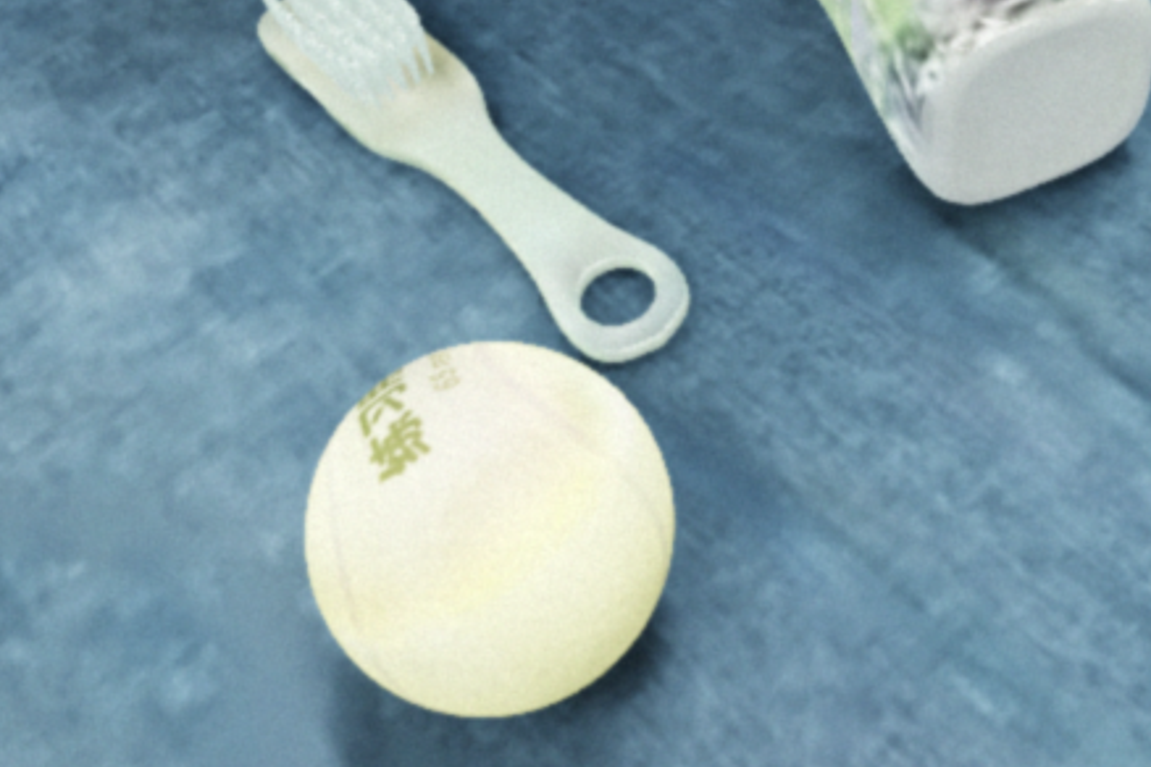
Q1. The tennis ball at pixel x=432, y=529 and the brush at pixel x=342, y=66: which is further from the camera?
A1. the brush

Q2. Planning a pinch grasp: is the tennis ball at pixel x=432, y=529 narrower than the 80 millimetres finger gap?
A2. yep

